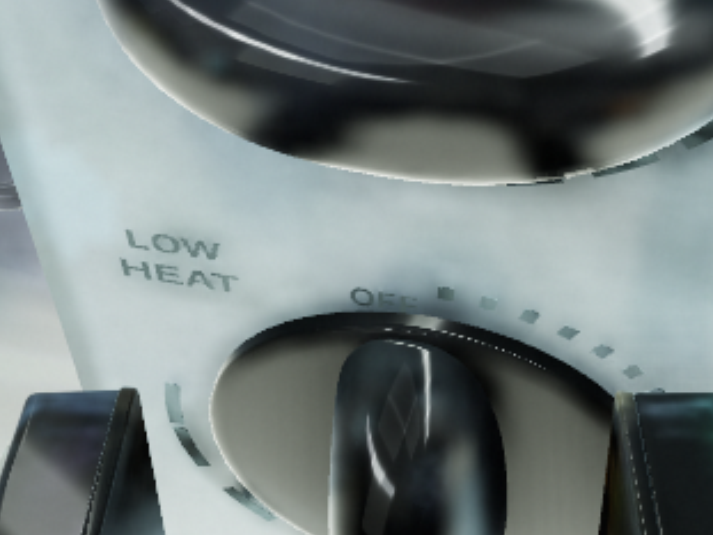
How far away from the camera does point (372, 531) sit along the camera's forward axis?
9.2 centimetres

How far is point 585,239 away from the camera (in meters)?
0.086

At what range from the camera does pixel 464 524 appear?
3.78 inches

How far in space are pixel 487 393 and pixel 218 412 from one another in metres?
0.023

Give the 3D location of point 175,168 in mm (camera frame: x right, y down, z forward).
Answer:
(-12, -6, 89)

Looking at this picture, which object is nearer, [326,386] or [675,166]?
[675,166]

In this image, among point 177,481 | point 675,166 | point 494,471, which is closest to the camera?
point 675,166

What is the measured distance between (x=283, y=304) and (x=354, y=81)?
4.4 cm

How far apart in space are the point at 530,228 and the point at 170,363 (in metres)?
0.035

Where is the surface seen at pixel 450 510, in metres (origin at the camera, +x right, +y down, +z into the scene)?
(0.007, 0.017, 0.094)

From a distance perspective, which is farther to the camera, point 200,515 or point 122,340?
point 200,515

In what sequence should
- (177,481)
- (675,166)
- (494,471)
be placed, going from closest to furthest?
1. (675,166)
2. (494,471)
3. (177,481)

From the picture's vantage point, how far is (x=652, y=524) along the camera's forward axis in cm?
7.6

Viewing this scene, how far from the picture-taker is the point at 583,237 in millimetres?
86

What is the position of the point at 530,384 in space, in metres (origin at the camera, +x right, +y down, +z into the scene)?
(0.012, 0.008, 0.096)

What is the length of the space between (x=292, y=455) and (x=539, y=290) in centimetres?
3.0

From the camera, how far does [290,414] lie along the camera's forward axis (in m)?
0.106

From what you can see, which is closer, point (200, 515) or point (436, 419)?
point (436, 419)

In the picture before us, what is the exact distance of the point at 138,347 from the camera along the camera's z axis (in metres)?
0.107

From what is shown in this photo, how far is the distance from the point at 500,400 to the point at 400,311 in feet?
0.033

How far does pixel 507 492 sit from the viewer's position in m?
0.108

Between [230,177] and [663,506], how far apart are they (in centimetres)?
3.4

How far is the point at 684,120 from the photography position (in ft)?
0.192
